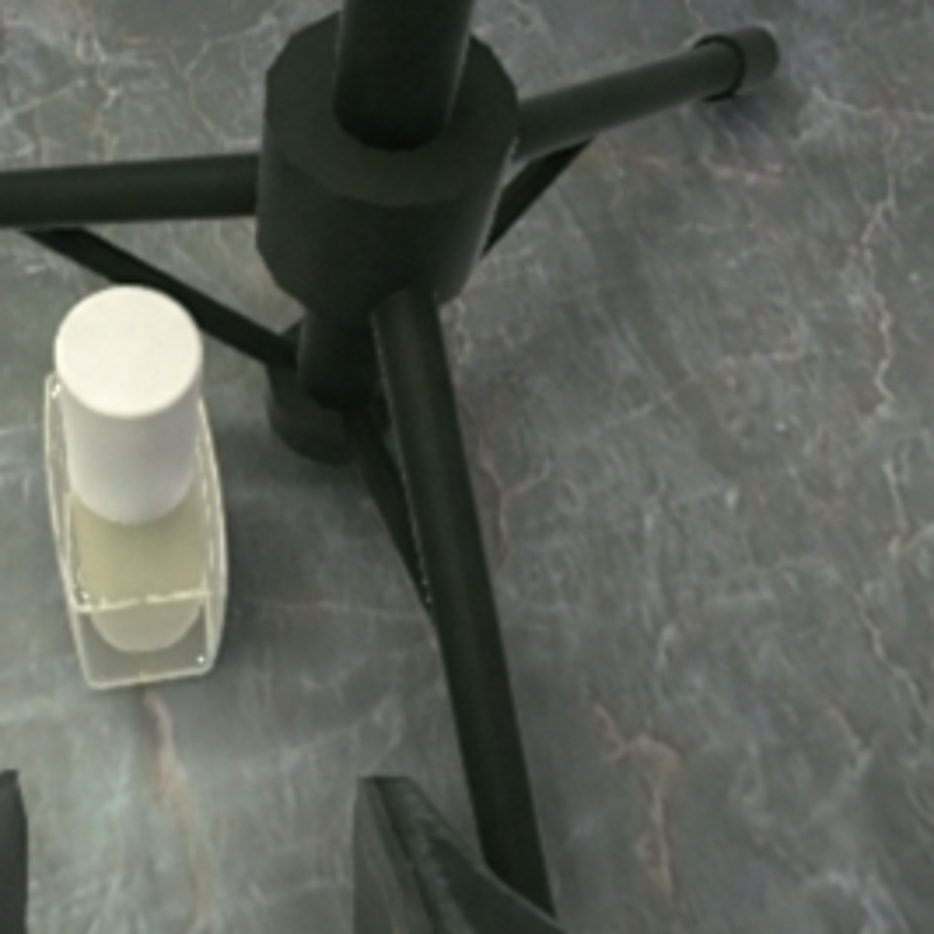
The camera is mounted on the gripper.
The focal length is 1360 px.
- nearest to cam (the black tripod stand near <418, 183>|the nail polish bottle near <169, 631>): black tripod stand
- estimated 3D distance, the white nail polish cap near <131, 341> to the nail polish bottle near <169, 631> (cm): 5
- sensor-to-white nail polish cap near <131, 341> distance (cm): 14
